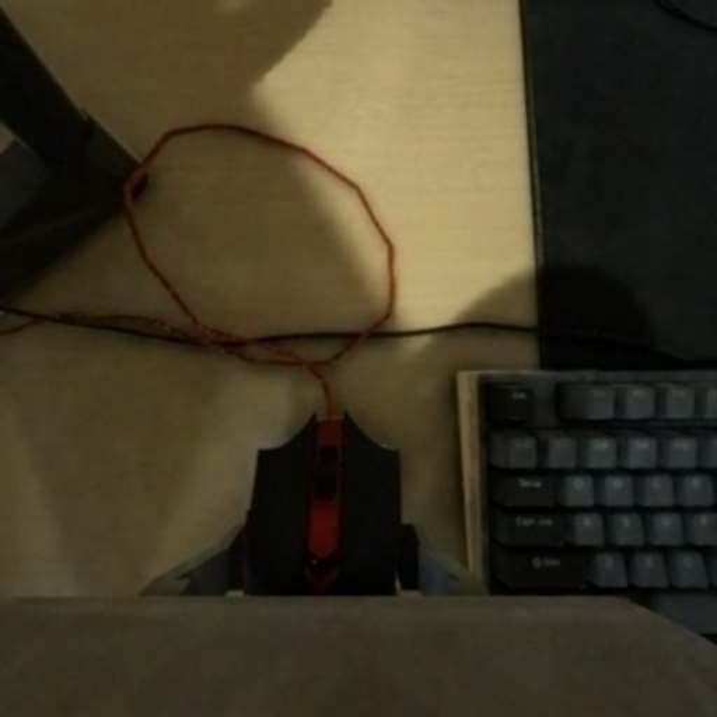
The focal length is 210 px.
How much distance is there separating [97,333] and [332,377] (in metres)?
0.168

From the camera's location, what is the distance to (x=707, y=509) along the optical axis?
10.6 centimetres

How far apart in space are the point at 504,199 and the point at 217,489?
0.285 meters

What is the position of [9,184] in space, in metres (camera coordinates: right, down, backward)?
(-0.212, -0.106, -0.128)

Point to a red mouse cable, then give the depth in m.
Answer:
(163, 139), 0.139 m

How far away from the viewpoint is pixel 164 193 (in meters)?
0.158

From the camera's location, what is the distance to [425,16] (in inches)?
6.83

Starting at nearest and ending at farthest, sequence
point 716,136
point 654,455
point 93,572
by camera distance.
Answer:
point 654,455
point 93,572
point 716,136

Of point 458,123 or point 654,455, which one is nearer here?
point 654,455

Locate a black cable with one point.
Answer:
(546, 329)

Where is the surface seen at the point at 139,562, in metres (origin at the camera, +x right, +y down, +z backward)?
(-0.138, 0.128, -0.133)

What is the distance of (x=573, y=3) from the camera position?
170mm

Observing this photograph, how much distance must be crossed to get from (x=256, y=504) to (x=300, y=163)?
22.2 cm

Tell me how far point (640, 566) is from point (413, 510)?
0.350 ft

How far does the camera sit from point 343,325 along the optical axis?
0.483 ft

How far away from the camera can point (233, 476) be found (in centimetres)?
13.7

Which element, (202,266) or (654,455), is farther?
(202,266)

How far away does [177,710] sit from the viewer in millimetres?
40

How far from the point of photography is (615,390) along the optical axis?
10.5 centimetres
